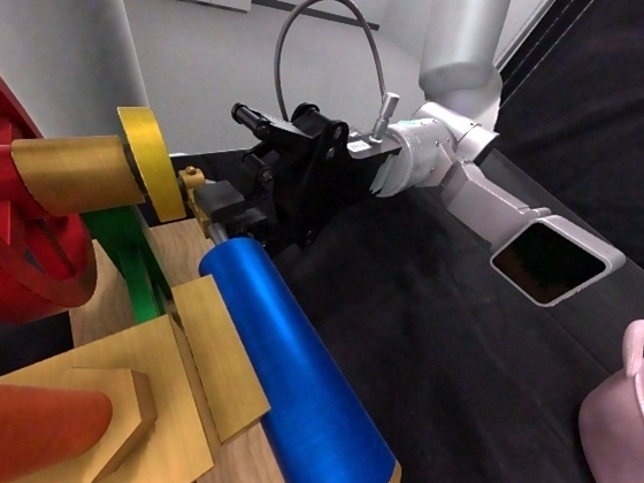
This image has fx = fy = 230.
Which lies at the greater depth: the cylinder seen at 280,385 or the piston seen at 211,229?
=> piston
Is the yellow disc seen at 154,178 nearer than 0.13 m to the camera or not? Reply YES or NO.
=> YES.
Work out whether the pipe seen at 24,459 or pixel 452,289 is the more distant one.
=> pixel 452,289
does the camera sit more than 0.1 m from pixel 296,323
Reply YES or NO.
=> NO.
